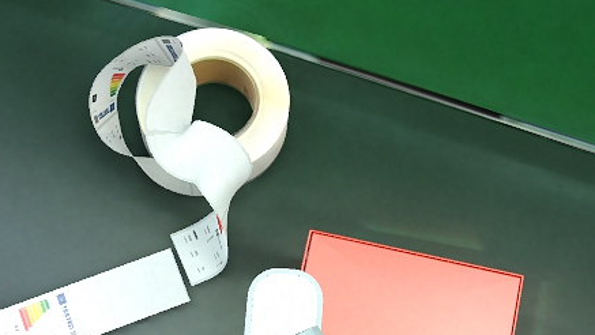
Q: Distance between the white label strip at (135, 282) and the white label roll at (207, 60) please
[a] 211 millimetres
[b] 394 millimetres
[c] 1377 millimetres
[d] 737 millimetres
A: [a] 211 millimetres
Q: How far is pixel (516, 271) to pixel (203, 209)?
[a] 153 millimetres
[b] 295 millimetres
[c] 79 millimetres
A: [b] 295 millimetres
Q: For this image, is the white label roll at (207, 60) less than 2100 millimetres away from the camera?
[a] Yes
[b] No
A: [a] Yes
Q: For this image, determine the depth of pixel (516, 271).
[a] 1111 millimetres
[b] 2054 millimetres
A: [a] 1111 millimetres
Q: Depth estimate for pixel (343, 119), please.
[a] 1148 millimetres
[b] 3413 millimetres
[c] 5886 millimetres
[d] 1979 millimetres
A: [a] 1148 millimetres
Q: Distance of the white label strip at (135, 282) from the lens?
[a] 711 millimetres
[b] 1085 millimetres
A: [b] 1085 millimetres
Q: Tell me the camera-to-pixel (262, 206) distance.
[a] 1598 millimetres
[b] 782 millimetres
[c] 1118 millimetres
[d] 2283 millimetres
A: [c] 1118 millimetres
